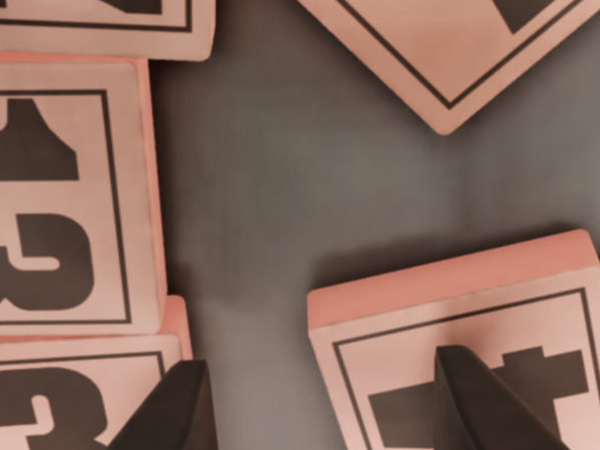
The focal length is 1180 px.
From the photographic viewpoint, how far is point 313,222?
0.120 meters

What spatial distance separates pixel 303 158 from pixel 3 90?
2.9 cm

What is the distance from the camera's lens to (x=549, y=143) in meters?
0.116

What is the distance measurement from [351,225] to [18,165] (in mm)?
34

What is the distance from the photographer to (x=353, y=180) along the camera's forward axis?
11.8cm

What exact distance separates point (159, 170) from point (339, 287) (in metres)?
0.023

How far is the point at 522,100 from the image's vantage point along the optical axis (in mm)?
113

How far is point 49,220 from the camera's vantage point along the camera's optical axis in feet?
0.369

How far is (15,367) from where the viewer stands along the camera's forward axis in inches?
4.79

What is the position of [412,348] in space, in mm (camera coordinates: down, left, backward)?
(13, -12, -121)

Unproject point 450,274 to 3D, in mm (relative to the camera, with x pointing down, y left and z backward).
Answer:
(5, -15, -120)

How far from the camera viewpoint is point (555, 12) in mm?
101

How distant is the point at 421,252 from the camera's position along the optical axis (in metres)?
0.123

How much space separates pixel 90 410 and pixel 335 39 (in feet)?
0.154

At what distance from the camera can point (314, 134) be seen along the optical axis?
4.53 inches

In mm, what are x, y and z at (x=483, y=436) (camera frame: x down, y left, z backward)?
(16, -14, -88)
